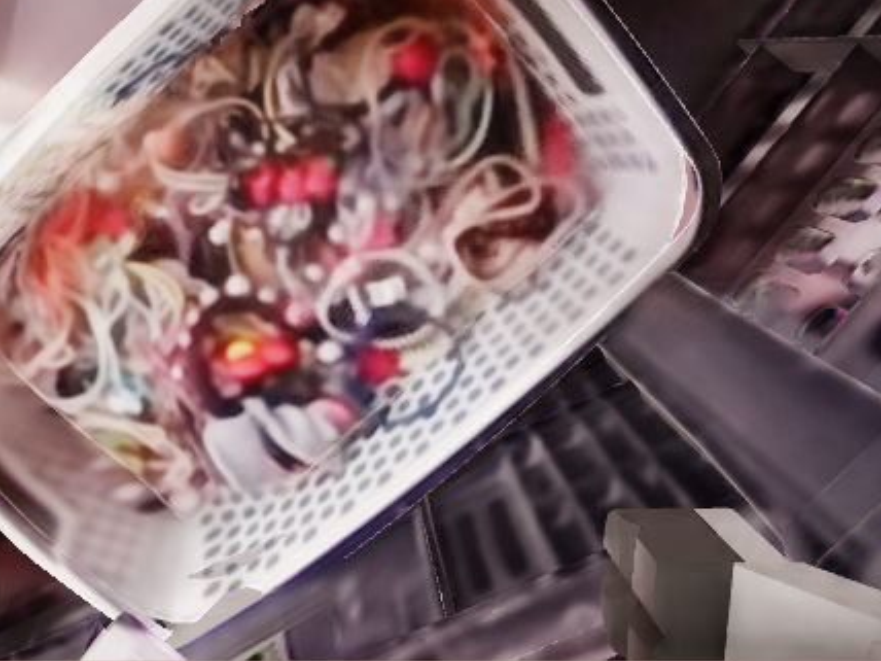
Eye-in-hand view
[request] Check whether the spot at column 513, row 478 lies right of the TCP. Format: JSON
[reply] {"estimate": true}
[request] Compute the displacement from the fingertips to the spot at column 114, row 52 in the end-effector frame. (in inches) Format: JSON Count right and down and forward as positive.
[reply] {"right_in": -2.8, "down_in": -3.2, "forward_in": 8.6}
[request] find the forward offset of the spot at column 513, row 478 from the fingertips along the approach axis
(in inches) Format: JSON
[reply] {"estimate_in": 9.2}
